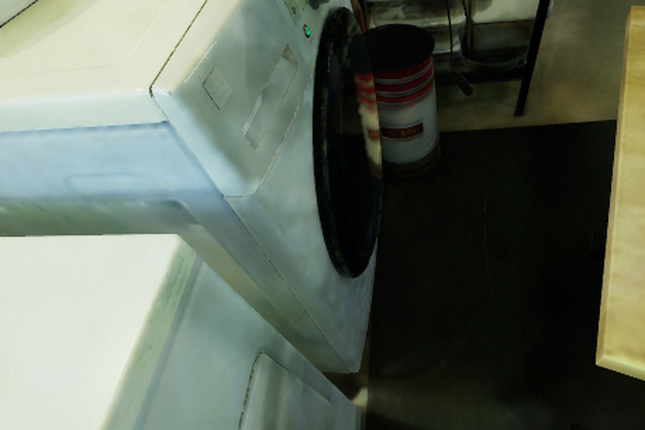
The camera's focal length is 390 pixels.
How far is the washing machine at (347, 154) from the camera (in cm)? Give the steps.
Actual size ≈ 49.1 cm
Edge pixels: (340, 7), (353, 277)
Size in the image = √((353 − 340)² + (277 − 7)²) = 270 px
Depth = focal length × actual size / size in the image = 390 × 49.1 / 270 = 70.9 cm
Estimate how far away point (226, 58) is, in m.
0.39
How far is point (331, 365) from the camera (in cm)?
104.9
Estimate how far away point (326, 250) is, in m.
0.66
